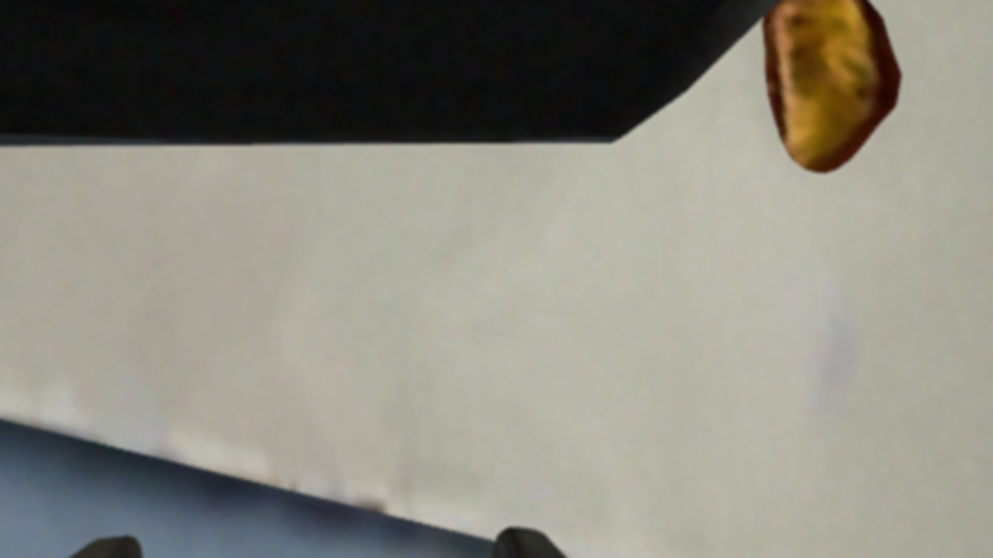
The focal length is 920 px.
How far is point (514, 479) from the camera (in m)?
0.158
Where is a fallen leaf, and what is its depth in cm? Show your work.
Location: (821, 104)
Edges: (767, 91), (891, 49)
Apparent size = sqrt((891 - 767)^2 + (91 - 49)^2) = 131 px
Physical size ≈ 2.4 cm
Depth = focal length * physical size / apparent size = 920 * 2.4 / 131 = 16.9 cm
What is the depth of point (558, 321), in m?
0.163
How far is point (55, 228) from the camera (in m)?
0.170
